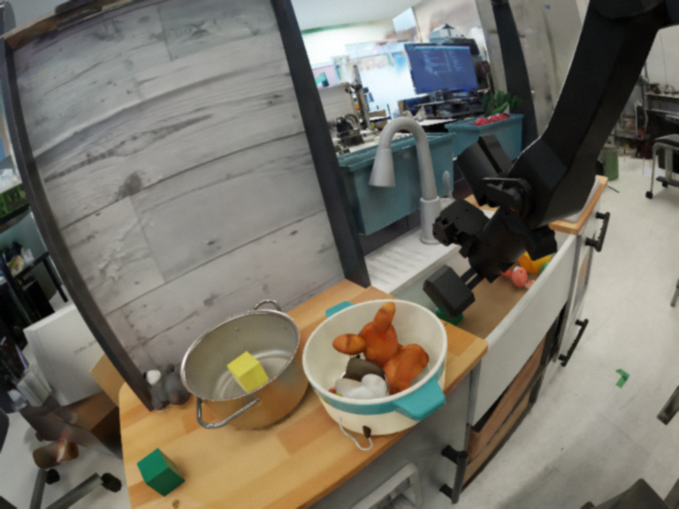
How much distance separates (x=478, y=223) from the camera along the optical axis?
36.6 cm

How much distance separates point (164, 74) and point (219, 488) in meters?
0.42

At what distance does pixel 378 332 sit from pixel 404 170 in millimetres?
303

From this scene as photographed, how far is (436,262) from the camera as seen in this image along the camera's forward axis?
469mm

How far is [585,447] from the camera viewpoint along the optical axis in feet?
1.73

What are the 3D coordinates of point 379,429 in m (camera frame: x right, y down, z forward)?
(0.032, 0.138, 0.221)

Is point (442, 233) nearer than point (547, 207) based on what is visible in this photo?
No

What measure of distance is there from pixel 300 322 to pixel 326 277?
85 mm

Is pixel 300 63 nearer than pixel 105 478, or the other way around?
pixel 300 63

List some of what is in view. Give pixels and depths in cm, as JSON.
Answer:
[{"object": "orange plush toy", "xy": [396, 367], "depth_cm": 25.6}, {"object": "green cube", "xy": [152, 467], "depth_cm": 19.8}, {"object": "grey plush toy", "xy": [164, 382], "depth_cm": 30.5}, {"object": "radish", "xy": [484, 120], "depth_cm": 63.3}, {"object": "silver pot", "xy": [203, 376], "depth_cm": 30.4}, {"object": "tap spout", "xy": [381, 170], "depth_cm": 41.9}]

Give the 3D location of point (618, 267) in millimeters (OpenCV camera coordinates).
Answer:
(1326, 61, 1072)

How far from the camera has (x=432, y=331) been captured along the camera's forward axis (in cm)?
27.3

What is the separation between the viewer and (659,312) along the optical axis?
2.485 ft

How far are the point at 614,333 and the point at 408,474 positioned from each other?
1.05m

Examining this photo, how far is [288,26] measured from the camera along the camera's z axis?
30.6cm

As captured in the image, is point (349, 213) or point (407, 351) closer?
point (407, 351)

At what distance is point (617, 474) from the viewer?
416mm

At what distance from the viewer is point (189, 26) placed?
26.3cm
